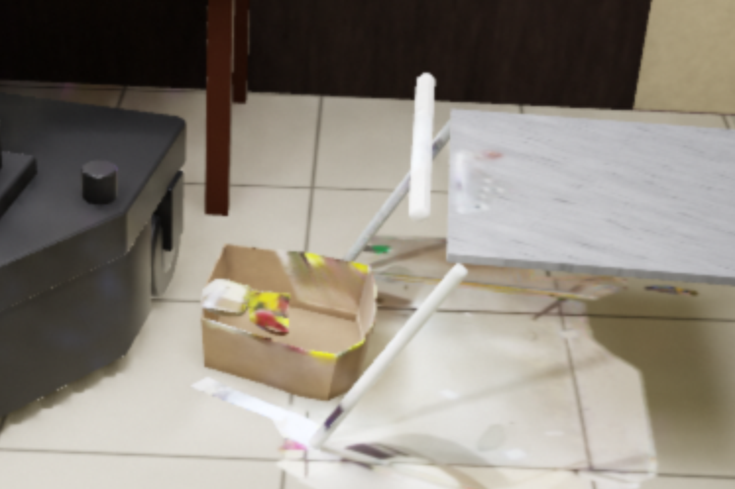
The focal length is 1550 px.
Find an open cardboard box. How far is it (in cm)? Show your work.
Location: (293, 313)
Edges: (200, 303), (371, 338)
Span in the image = sqrt((371 - 200)^2 + (338 - 303)^2) = 175 px
Actual span ≈ 26.3 cm
Distance from the camera = focal length * actual span / span in the image = 1550 * 26.3 / 175 = 232.9 cm
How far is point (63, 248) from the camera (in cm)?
218.5
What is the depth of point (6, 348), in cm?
219.0
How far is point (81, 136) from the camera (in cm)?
245.3
